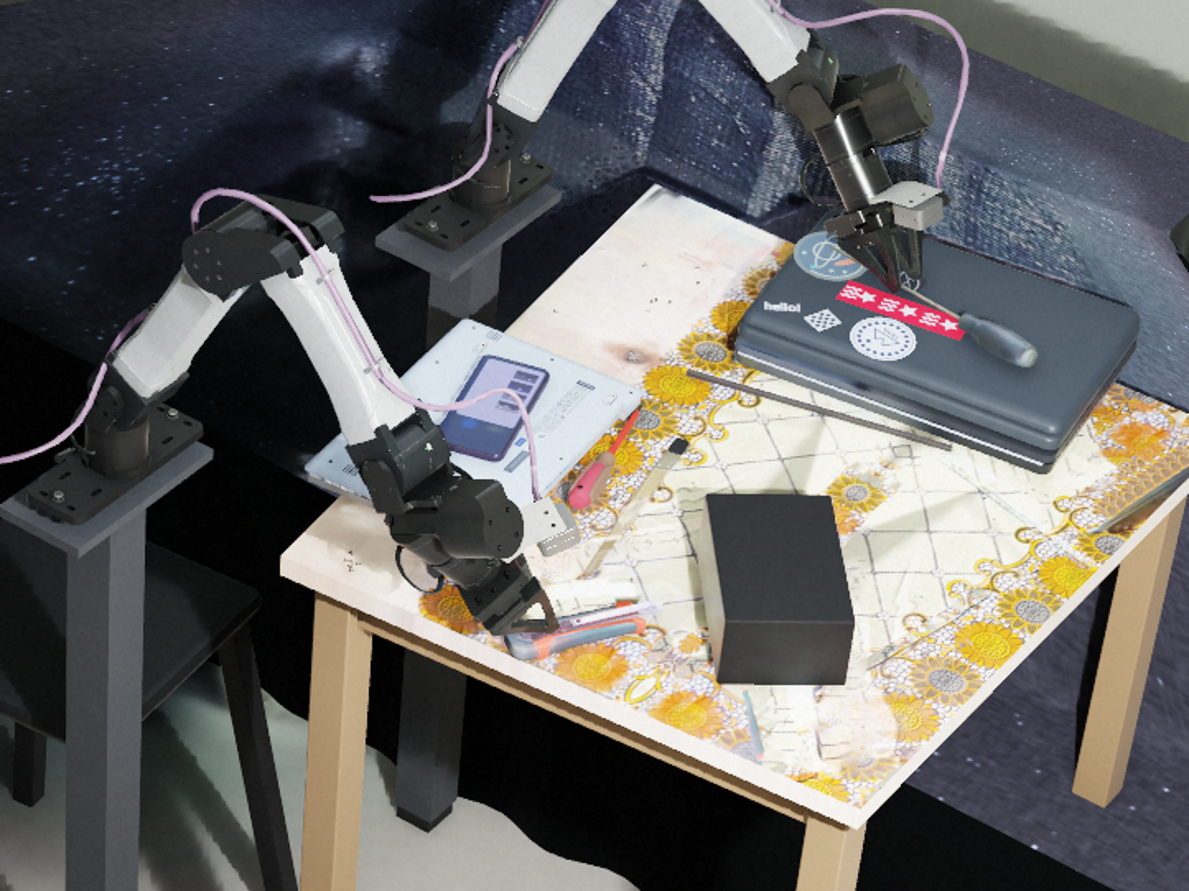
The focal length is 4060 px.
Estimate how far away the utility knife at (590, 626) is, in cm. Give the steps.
True size ≈ 16.5 cm
Endpoints: (508, 649), (661, 608)
Size in pixels = √((661 − 508)² + (649 − 608)²) = 158 px
Depth = focal length × true size / size in pixels = 4060 × 16.5 / 158 = 424.0 cm
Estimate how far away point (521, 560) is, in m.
3.915
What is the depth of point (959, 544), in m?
4.213
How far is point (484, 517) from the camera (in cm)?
377.8
